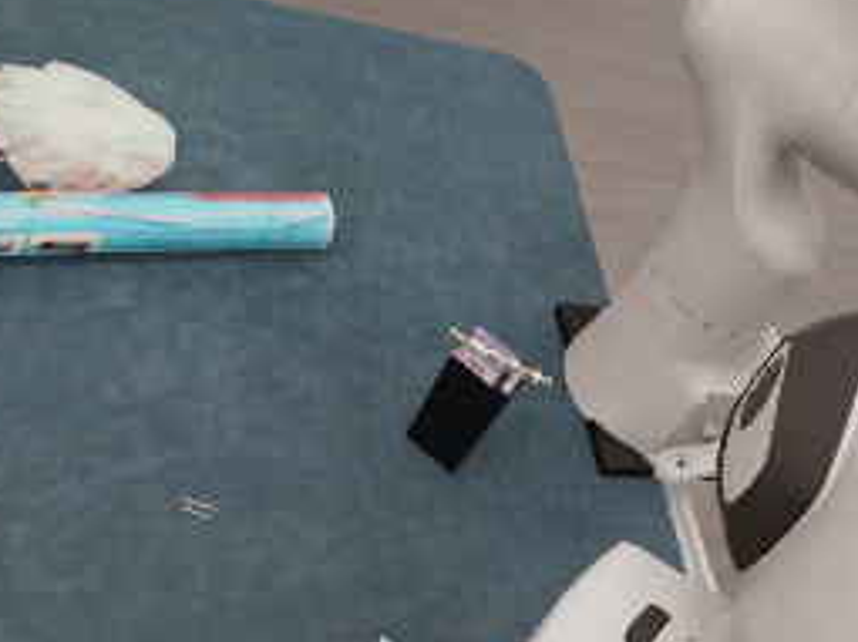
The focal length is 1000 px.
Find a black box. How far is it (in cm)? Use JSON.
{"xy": [455, 401], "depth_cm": 70.3}
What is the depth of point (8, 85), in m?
0.778
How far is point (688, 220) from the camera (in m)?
0.737
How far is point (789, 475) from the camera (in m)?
0.321
